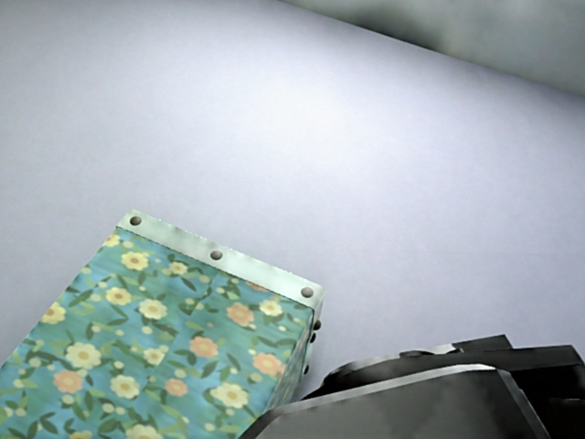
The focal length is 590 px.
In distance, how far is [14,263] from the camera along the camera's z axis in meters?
0.412

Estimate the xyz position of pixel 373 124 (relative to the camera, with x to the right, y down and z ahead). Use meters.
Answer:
(0.072, -0.084, 0.529)

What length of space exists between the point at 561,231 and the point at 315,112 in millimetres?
225

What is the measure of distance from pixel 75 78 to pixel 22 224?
171 millimetres

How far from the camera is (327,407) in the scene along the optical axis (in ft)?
0.286

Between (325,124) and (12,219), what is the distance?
267mm

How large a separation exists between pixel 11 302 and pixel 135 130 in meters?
0.180

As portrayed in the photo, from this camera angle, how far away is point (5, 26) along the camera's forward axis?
582 millimetres

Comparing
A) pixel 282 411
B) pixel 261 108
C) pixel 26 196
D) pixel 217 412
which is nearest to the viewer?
pixel 282 411

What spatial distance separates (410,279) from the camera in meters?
0.428

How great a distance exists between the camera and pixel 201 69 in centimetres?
56.1

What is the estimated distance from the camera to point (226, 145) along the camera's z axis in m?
0.500

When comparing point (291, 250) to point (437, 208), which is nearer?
point (291, 250)

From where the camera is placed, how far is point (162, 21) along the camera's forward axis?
60.6 cm

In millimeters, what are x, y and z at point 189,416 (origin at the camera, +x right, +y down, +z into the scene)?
(-46, 89, 266)

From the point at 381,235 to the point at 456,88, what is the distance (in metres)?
0.201

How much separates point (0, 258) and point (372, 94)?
1.132ft

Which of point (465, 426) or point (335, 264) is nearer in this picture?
point (465, 426)

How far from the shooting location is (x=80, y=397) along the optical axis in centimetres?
26.8

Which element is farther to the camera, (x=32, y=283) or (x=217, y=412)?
(x=32, y=283)

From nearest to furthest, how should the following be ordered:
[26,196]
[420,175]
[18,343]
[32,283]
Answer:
1. [18,343]
2. [32,283]
3. [26,196]
4. [420,175]

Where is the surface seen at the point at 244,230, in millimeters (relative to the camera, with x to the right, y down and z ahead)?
(-36, 8, 445)

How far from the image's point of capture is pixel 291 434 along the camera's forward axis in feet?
0.273
